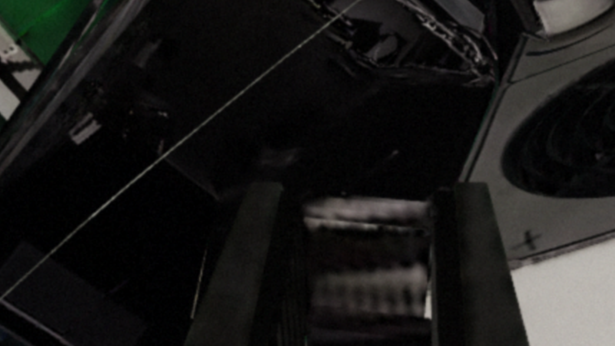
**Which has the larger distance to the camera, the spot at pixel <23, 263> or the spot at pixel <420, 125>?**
the spot at pixel <23, 263>

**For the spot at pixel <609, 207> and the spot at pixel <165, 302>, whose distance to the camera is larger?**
the spot at pixel <165, 302>

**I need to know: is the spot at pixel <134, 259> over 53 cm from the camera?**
no

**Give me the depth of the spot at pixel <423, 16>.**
about 30.1 cm

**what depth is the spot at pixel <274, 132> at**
about 44.0 cm

